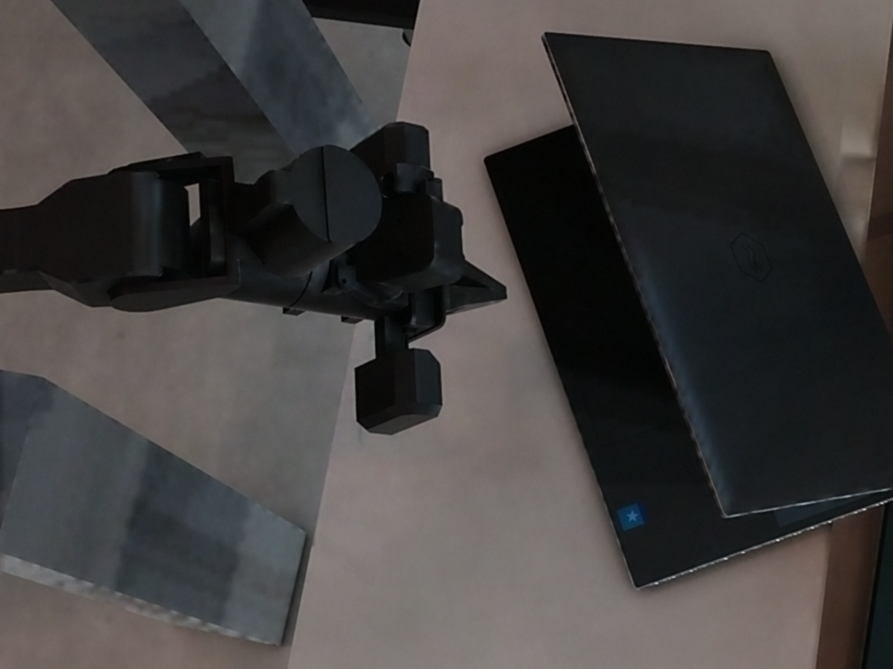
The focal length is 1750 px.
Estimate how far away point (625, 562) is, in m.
1.328
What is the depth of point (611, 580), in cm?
134.3
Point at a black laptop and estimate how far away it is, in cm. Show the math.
Pixel: (657, 192)
Endpoints: (615, 37), (792, 535)
Apparent size = √((792 − 615)² + (535 − 37)²) = 529 px
Real size ≈ 39.6 cm
Depth = focal length × real size ÷ apparent size = 1750 × 39.6 ÷ 529 = 131.0 cm
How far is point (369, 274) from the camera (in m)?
1.017
